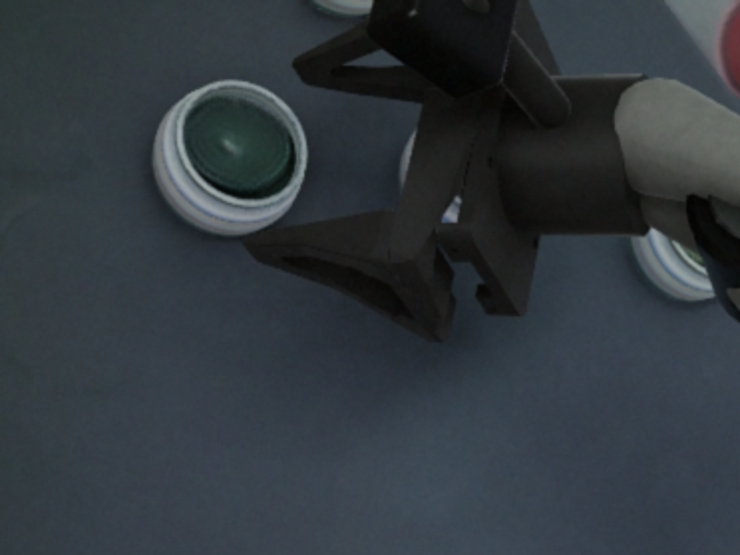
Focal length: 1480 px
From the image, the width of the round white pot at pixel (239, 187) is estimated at 0.066 m.
